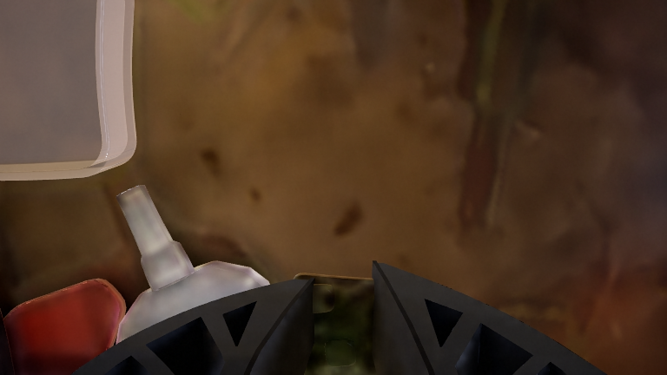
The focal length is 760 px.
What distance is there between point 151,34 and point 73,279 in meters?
0.075

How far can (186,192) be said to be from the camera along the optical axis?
0.217 m

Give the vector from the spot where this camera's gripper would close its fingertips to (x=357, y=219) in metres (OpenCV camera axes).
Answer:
(0.005, -0.010, 0.086)

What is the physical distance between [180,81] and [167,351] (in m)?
0.133

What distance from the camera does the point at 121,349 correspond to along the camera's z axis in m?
0.088

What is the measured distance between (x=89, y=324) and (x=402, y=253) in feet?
0.291

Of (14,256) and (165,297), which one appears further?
(14,256)

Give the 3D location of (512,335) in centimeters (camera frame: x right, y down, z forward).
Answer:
(2.2, 1.8, 9.3)

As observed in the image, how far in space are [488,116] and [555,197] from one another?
0.092 feet

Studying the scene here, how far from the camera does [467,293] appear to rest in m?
0.208

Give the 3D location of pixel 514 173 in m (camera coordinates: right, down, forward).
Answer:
(0.049, -0.004, 0.204)

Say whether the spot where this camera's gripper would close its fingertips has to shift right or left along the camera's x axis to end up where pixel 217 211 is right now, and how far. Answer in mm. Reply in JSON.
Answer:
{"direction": "left", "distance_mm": 34}

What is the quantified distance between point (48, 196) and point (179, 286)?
2.35 inches

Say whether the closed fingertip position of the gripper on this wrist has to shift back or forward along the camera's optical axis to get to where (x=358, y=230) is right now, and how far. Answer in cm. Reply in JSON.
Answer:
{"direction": "forward", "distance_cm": 8.6}

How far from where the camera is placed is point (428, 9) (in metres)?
0.205

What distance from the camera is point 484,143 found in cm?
20.5

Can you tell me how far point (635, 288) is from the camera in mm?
202

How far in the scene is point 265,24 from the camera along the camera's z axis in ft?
0.694

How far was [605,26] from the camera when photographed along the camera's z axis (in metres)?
0.199

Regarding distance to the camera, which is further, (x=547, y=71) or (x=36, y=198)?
(x=36, y=198)

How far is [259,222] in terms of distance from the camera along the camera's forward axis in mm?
215

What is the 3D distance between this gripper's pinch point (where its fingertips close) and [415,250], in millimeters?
87

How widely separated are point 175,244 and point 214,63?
0.179 ft

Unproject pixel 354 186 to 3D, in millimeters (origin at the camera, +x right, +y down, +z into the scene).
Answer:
(6, 0, 210)
